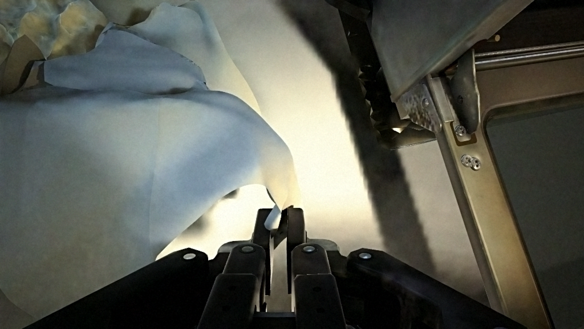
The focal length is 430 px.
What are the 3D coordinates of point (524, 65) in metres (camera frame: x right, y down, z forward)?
(0.141, -0.060, 0.258)

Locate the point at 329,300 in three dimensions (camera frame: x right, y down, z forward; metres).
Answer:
(0.010, 0.035, 0.111)

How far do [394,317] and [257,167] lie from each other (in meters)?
0.067

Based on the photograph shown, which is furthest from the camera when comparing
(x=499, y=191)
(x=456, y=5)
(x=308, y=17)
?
(x=308, y=17)

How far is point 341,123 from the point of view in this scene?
0.989ft

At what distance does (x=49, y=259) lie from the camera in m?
0.167

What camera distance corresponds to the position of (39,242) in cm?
16.5

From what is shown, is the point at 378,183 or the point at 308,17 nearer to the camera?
the point at 378,183

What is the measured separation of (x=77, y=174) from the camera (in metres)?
0.161

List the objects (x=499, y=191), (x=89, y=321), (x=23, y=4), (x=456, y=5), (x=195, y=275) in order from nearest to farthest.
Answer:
1. (x=89, y=321)
2. (x=195, y=275)
3. (x=456, y=5)
4. (x=499, y=191)
5. (x=23, y=4)

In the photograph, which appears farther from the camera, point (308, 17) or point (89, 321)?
point (308, 17)

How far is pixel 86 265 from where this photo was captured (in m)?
0.169

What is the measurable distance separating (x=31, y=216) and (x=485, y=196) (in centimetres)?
21.3

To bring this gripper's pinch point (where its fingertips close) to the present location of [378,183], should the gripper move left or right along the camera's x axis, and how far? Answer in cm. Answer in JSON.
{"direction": "right", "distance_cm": 6.5}

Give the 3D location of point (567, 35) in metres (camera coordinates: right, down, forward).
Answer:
(0.178, -0.083, 0.274)

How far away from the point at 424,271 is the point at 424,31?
154 millimetres

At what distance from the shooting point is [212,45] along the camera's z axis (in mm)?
242

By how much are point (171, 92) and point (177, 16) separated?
90 mm

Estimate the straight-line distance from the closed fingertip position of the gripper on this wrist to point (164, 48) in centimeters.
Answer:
10.3

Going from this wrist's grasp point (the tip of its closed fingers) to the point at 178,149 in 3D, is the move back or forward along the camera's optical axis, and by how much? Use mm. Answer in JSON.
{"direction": "back", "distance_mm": 37}

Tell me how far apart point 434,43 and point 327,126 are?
0.097 m

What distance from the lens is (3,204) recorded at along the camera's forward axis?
0.167 meters

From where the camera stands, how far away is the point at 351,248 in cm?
27.7

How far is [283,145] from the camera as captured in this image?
16.5cm

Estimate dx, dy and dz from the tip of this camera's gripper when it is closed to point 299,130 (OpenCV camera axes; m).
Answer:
(0.010, -0.053, 0.100)

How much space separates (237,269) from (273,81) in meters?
0.189
